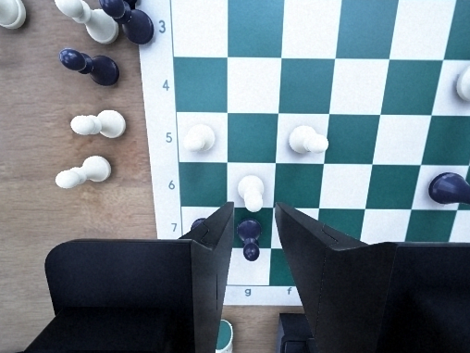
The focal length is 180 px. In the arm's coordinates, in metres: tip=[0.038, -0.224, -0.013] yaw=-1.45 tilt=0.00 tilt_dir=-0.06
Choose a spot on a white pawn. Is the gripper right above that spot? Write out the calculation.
White pawn: at (250, 183)
Spot straight below the gripper: (253, 206)
Error right in the image ≈ 0.000 m
Error up in the image ≈ 0.006 m
Image right, in the arm's axes = (cos(yaw), sin(yaw)) = (cos(-1.45), sin(-1.45)) = (0.121, -0.993)
Image up, in the arm's axes = (-sin(yaw), cos(yaw)) = (0.993, 0.121)
Move = error right × image right + error up × image up = 0.000 × (0.121, -0.993) + 0.006 × (0.993, 0.121) = (0.006, 0.001) m
New position = tip + move = (0.038, -0.224) + (0.006, 0.001) = (0.044, -0.223) m
Length of the move = √(0.006² + 0.001²) = 0.006 m
Lined up (within 0.02 m)? 0.006 < 0.02, so yes
